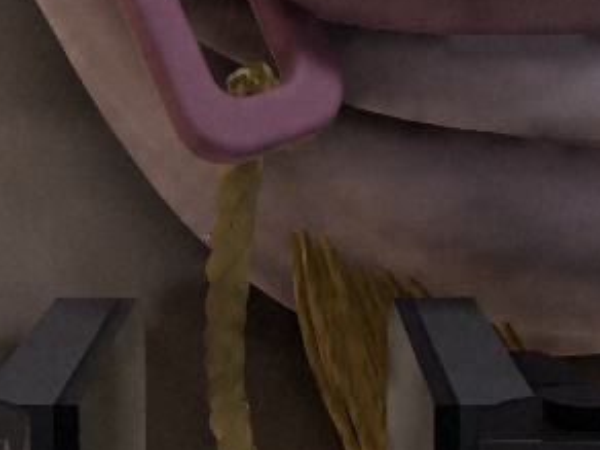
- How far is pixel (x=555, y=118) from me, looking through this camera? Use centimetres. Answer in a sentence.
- The depth is 12.6 centimetres.
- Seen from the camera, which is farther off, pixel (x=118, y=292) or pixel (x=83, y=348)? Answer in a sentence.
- That would be pixel (x=118, y=292).
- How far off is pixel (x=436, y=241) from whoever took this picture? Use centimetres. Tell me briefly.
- 15.1 centimetres, roughly.
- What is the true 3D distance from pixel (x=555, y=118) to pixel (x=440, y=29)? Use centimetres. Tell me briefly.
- Just about 1.0 centimetres.
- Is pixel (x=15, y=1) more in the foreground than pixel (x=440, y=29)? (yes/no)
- no
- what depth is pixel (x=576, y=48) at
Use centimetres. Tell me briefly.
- About 12.3 centimetres from the camera.
